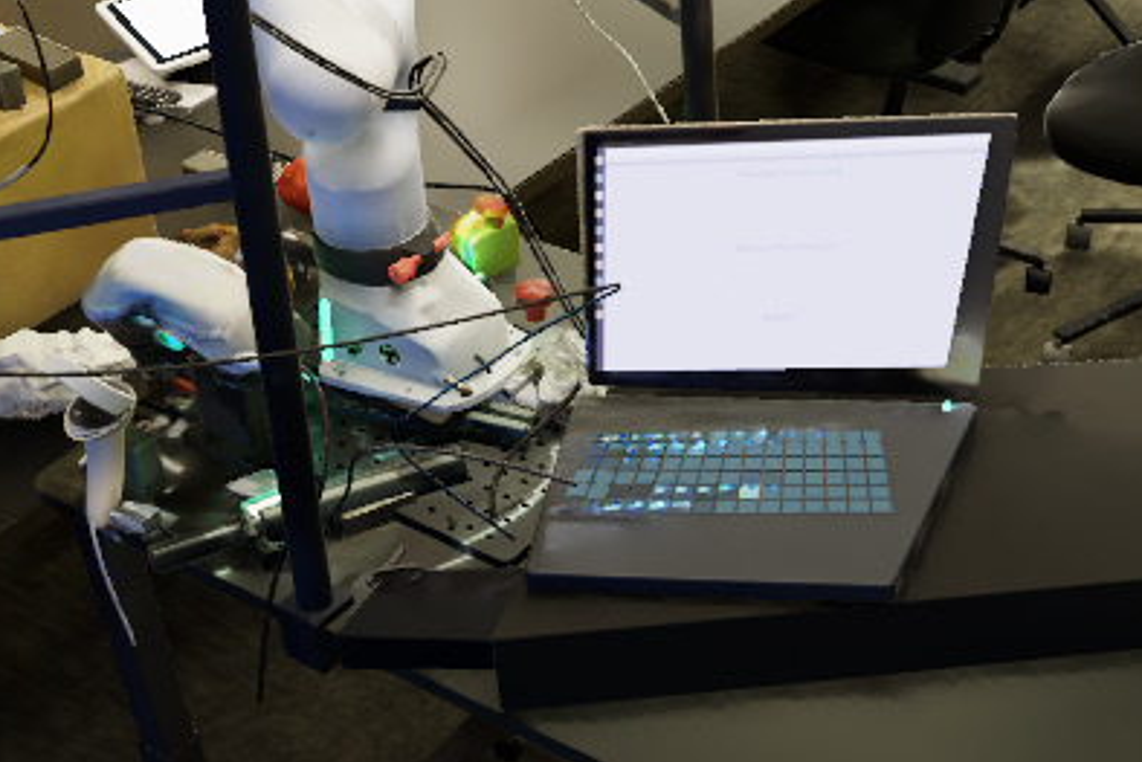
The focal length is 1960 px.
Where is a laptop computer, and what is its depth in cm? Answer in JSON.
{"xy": [824, 207], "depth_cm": 173.7}
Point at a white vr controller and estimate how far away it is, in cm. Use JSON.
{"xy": [94, 430], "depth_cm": 181.8}
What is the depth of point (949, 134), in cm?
169.5
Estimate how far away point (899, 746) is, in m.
1.625
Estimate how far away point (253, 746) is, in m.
2.819
